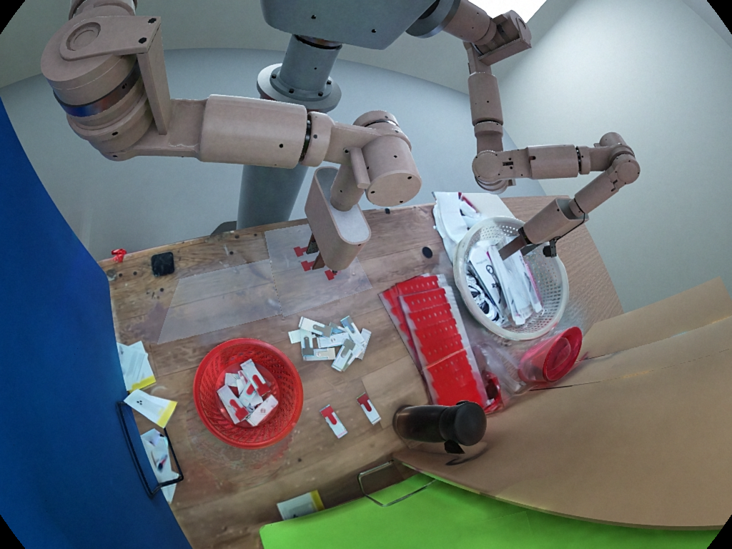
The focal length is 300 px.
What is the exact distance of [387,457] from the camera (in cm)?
51.8

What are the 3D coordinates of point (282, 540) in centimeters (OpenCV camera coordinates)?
(-12.6, 39.9, 31.6)

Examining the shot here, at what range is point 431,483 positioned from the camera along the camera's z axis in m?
0.44

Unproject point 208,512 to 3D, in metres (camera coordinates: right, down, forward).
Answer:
(-0.267, 0.403, 0.348)

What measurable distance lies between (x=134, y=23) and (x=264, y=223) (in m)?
0.78

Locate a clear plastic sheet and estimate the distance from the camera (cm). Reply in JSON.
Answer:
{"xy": [217, 298], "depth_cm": 51.0}

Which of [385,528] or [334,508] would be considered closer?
[385,528]

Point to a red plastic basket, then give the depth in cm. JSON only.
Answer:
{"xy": [229, 367], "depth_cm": 46.9}

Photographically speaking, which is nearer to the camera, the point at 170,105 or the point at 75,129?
the point at 75,129

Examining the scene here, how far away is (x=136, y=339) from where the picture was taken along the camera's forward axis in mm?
416

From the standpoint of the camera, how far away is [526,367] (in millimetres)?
713

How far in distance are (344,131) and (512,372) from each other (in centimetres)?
75.1

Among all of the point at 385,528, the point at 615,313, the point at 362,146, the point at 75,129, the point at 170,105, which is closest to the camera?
the point at 75,129

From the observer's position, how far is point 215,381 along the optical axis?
1.460 ft

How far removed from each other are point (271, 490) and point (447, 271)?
0.65 metres

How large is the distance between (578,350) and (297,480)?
851 mm

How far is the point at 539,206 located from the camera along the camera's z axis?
119.8 cm

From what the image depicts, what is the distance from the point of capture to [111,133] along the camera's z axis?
147 millimetres

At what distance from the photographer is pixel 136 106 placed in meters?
0.15
